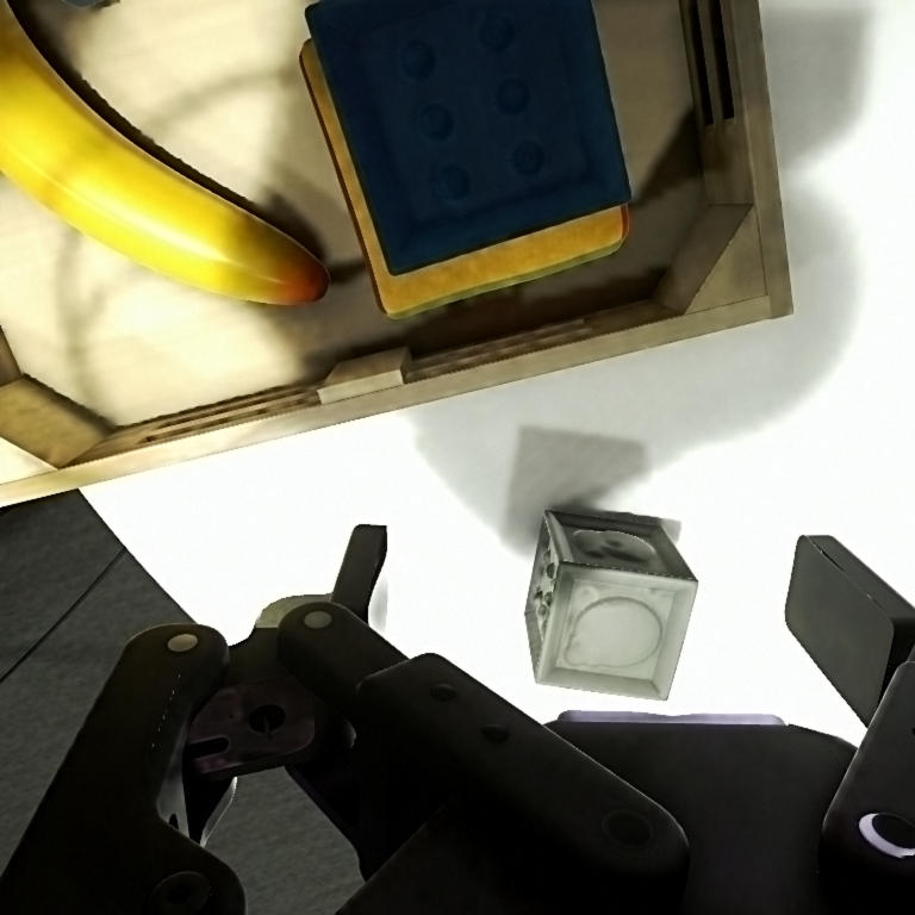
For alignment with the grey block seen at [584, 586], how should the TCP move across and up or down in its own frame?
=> right 0.8 inches, down 2.5 inches
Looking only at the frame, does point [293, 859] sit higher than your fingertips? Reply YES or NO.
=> NO
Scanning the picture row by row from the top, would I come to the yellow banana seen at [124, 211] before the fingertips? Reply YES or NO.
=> YES
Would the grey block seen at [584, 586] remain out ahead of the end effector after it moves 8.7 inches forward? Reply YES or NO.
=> NO
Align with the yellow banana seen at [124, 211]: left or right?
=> left
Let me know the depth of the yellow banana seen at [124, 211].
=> approx. 10.0 inches
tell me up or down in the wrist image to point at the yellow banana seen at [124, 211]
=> up
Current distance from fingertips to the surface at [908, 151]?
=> approx. 9.0 inches
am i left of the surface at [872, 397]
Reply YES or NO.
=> YES
